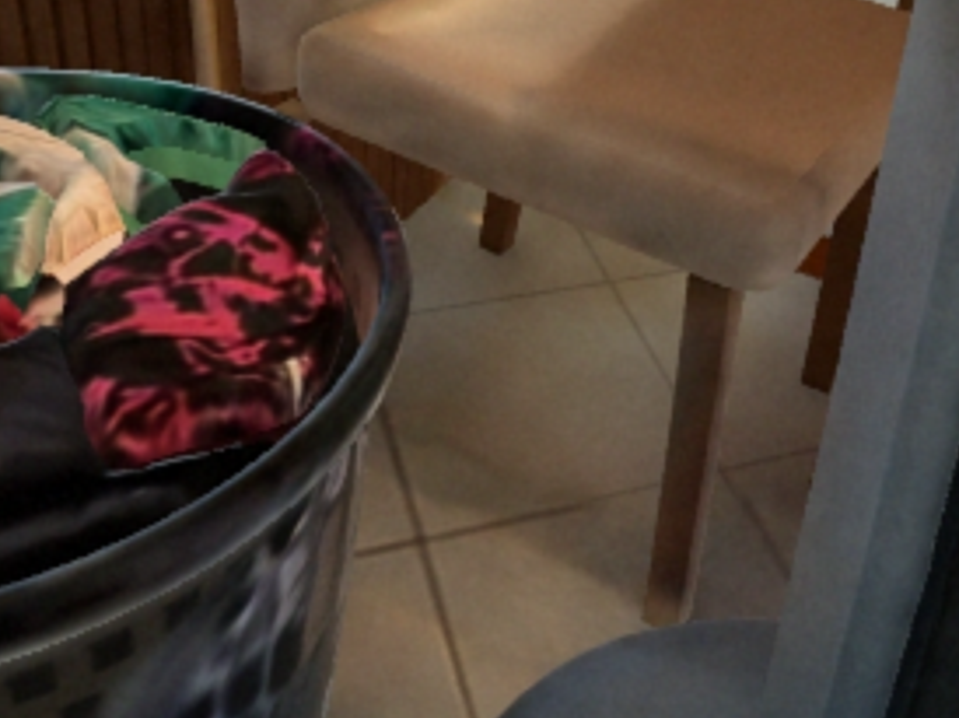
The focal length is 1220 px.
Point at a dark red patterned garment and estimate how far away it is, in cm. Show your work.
Position in the image: (211, 306)
Edges: (63, 357), (342, 274)
Size in pixels = sqrt((342 - 63)^2 + (357 - 274)^2) = 291 px
Physical size: about 13.4 cm
Depth = focal length * physical size / size in pixels = 1220 * 13.4 / 291 = 56.2 cm
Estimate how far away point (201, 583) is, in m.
0.501
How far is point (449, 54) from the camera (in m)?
0.987
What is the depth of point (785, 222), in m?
0.851
